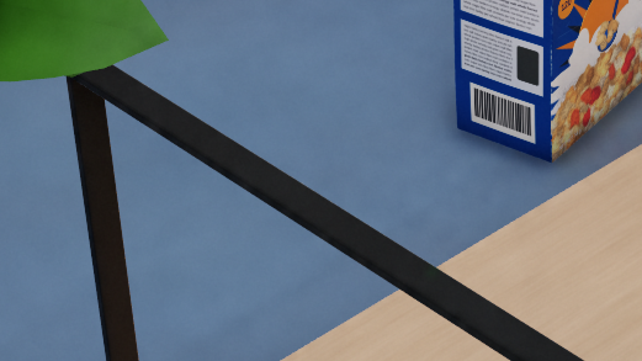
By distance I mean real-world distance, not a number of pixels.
[INFO] distance from the point at 380,311 to the point at 595,73: 183 mm
[INFO] more distant: the point at 137,19 or the point at 271,69: the point at 271,69
[INFO] the point at 398,194 depth value: 932 mm
